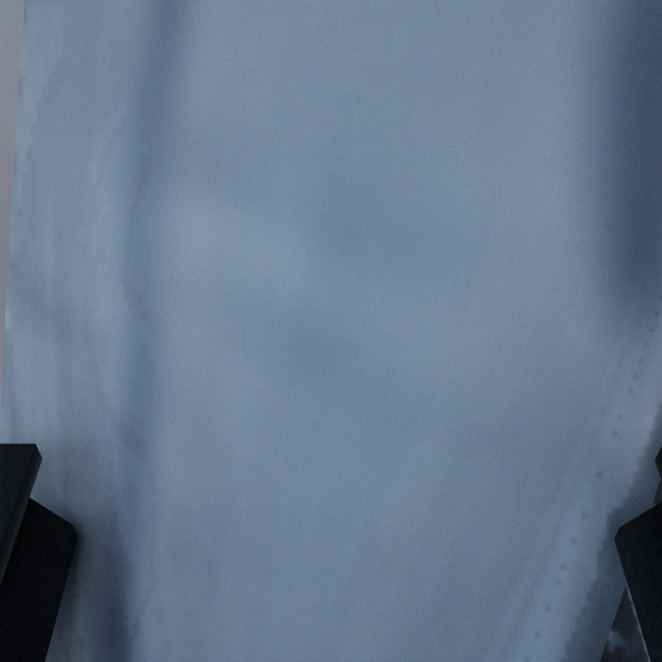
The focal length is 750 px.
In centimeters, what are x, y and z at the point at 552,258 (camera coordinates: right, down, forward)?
(2.9, -1.0, 9.9)

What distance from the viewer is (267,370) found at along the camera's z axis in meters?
0.097

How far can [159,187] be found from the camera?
0.098 metres

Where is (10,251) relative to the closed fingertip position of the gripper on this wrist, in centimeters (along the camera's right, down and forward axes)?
(-5.3, -2.5, 1.5)

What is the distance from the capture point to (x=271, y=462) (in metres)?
0.097

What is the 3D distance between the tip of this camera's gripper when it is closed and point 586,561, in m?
0.042

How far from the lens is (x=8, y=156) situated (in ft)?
1.744

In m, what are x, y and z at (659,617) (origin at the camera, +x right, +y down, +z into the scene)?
(0.040, 0.035, 0.091)

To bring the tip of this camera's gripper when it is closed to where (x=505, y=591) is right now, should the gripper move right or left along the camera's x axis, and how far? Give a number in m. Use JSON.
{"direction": "right", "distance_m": 0.022}

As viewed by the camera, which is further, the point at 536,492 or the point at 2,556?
the point at 536,492

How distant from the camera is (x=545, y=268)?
9.9 centimetres

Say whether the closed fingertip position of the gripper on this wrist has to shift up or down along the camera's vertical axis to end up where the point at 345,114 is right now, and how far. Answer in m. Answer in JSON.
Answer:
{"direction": "up", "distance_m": 0.040}

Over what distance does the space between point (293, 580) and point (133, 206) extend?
5.3 centimetres

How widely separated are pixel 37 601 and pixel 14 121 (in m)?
0.512

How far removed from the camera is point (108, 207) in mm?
100

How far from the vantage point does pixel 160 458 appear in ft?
0.322

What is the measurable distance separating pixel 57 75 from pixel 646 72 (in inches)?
3.19

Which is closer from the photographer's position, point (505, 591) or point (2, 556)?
point (2, 556)

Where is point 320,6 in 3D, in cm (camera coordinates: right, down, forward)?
(-0.1, -4.2, 9.6)

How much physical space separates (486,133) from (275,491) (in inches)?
2.12

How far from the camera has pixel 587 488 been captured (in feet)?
0.348

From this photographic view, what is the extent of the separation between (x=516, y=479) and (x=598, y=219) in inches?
1.44

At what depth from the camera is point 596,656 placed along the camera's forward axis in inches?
4.90
